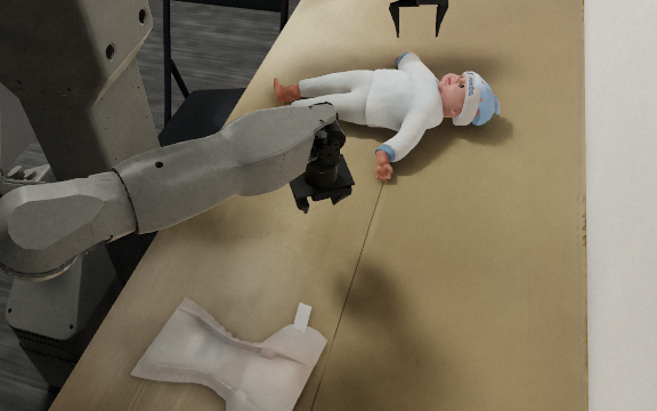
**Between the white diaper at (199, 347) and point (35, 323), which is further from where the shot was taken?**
point (35, 323)

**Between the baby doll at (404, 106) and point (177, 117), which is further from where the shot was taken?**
point (177, 117)

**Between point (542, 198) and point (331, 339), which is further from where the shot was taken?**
point (542, 198)

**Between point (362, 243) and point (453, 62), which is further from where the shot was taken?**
point (453, 62)

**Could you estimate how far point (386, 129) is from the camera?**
around 143 cm

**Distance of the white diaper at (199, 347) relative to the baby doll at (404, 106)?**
around 68 cm

